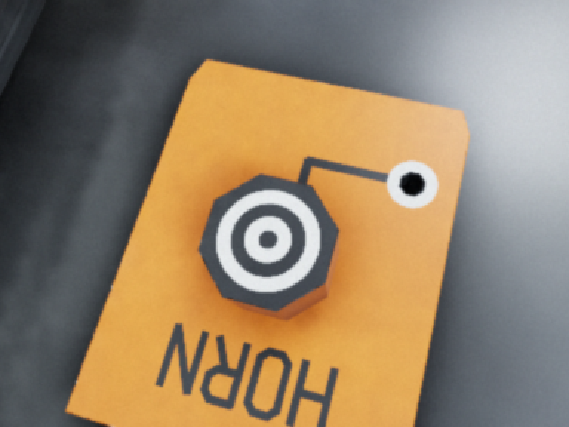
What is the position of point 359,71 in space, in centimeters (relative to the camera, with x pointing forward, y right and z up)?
(14.9, 2.3, 4.3)

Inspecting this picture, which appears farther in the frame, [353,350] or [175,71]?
[175,71]

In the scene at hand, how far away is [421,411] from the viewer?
0.12 m

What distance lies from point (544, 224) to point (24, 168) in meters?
0.15

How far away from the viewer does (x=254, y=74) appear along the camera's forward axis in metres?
0.14

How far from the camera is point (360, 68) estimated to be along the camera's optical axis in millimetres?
149

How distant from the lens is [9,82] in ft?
0.53

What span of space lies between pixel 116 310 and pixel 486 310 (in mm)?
94

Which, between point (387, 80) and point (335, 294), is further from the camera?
point (387, 80)

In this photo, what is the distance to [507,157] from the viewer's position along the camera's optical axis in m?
0.14

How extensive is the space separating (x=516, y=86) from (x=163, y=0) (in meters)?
0.11

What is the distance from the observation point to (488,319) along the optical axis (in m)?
0.12

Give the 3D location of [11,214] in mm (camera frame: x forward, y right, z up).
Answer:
(147, -79, 0)

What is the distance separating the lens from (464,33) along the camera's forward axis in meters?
0.15

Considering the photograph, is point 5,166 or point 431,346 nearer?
point 431,346

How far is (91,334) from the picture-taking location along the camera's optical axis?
0.13m

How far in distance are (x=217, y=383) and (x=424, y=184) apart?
0.07 meters
